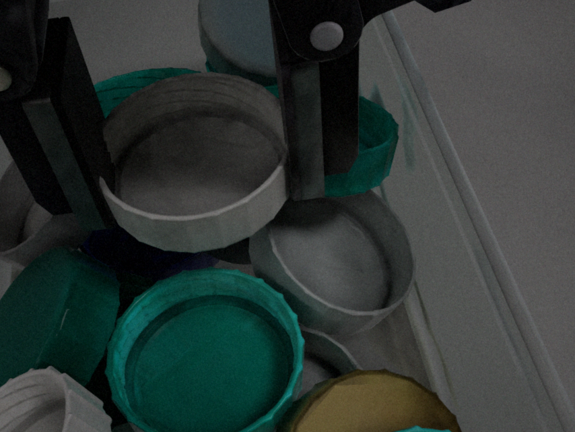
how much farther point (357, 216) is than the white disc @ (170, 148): 31 millimetres
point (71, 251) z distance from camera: 157 millimetres
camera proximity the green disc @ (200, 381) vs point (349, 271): the green disc @ (200, 381)
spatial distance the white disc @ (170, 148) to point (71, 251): 32 millimetres
